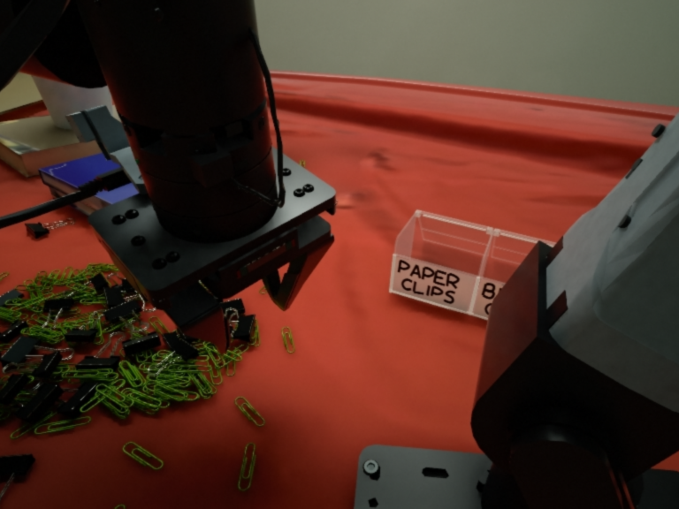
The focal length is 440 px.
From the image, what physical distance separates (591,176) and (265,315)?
605 mm

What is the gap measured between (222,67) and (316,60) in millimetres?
1802

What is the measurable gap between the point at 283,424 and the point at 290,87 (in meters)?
0.876

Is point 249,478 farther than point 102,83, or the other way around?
point 249,478

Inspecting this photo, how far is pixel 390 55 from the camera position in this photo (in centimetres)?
175.6

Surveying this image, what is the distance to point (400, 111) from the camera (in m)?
0.877

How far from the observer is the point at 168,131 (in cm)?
16.6

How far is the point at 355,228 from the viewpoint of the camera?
537 mm

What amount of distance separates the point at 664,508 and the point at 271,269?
10.00 inches

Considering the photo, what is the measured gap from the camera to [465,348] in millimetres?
367

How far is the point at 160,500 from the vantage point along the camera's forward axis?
0.264 m

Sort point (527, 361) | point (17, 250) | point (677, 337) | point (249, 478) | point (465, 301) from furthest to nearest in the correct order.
point (17, 250), point (465, 301), point (249, 478), point (527, 361), point (677, 337)

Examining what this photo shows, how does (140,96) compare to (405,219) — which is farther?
(405,219)

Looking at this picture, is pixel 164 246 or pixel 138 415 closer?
pixel 164 246

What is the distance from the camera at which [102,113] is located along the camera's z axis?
250mm

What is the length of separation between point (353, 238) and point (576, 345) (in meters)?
0.392

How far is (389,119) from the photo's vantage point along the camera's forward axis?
87.7 cm

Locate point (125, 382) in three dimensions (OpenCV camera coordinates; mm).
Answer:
(-152, 92, 337)

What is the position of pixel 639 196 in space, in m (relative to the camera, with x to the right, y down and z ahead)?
(0.090, -0.017, 0.124)

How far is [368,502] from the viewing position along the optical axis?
0.239 m

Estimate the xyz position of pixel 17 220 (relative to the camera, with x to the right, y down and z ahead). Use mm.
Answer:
(-161, -17, 242)

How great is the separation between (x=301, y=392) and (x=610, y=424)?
0.225 metres

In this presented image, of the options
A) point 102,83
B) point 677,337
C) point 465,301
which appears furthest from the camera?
point 465,301
